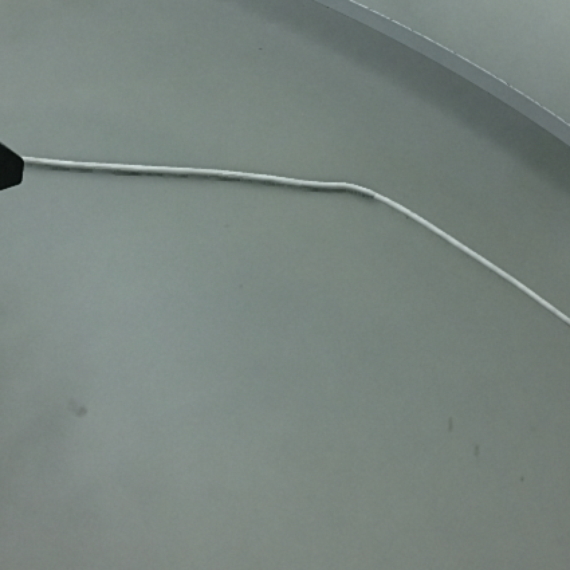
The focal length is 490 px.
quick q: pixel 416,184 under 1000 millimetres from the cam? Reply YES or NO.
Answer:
YES.
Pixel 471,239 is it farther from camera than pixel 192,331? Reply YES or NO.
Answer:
YES.
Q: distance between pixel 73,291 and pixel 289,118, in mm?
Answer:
292
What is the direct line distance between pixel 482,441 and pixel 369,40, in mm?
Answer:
582
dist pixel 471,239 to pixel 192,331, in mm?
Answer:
280
